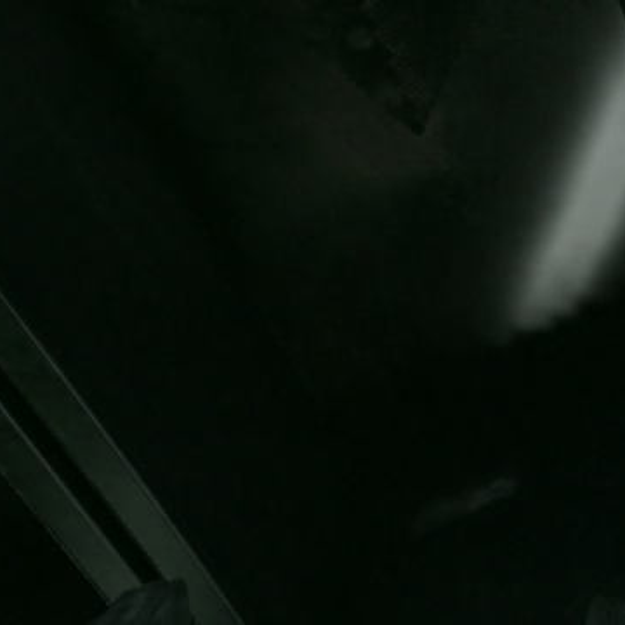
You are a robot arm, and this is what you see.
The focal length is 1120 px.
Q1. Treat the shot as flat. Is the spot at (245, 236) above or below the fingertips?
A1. above

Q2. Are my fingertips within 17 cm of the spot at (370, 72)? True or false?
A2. true

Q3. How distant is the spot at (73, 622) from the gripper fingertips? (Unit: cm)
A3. 16.6

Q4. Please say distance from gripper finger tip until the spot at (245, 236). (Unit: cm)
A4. 12.0

